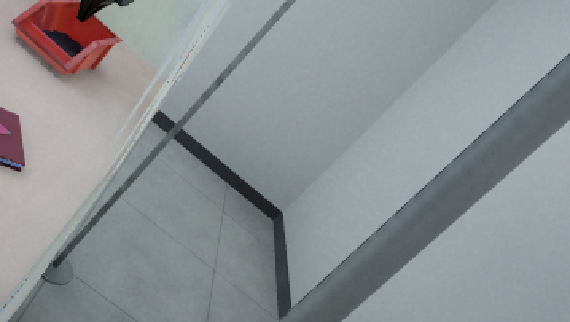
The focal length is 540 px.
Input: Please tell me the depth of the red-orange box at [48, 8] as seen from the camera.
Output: Roughly 3.0 feet
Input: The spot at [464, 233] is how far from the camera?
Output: Roughly 6.3 feet
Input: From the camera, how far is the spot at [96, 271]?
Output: Roughly 5.9 feet
